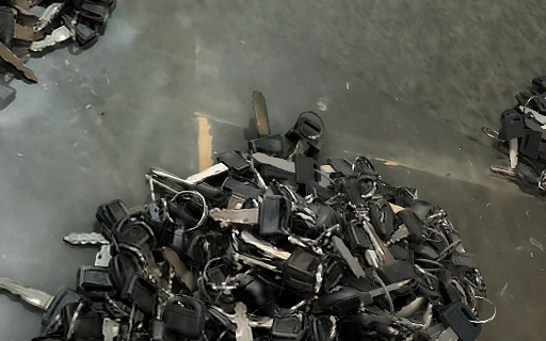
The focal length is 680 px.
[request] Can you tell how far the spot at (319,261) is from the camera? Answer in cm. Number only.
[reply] 39.6
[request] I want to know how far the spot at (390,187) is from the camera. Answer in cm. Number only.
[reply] 50.9
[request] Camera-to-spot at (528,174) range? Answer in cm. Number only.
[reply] 60.8
